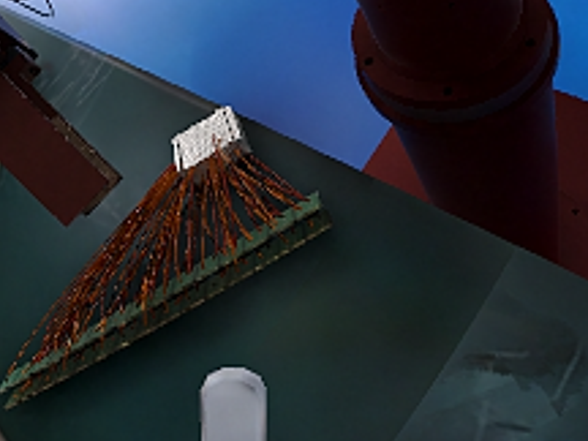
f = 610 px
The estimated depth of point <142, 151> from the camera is 0.47 m.
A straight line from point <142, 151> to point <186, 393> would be 0.20 m long.
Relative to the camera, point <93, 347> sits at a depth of 0.39 m.
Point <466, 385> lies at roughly 0.30 m from the camera.
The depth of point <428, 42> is 0.33 m.
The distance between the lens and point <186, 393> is 0.37 m.
